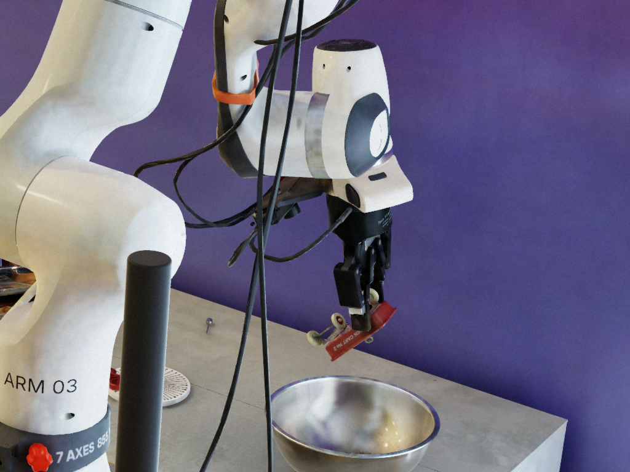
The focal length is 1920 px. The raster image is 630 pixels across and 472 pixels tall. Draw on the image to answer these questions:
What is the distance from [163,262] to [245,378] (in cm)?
111.9

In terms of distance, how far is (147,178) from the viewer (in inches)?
101.89

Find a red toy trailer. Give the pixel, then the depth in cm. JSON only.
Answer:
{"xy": [338, 341], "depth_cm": 231.7}

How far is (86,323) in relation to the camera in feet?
5.547

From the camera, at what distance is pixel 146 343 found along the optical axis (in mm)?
1279

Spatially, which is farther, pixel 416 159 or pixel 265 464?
pixel 416 159

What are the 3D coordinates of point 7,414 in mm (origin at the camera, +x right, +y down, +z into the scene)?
(-280, 163, 1742)

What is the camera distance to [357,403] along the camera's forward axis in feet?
7.338

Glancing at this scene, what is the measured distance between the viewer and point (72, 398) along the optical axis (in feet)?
5.687

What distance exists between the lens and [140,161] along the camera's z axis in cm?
258.5

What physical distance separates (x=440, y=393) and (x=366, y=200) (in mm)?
351

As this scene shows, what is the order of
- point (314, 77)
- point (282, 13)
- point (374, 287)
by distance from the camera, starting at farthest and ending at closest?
point (374, 287), point (314, 77), point (282, 13)

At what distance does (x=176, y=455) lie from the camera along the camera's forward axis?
85.72 inches

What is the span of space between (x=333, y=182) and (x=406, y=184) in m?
0.086

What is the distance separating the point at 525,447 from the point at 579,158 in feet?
1.143

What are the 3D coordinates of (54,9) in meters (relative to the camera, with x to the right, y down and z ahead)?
(-0.351, -0.305, 2.578)

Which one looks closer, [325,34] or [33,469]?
[33,469]

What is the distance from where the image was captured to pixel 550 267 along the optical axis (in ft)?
7.655
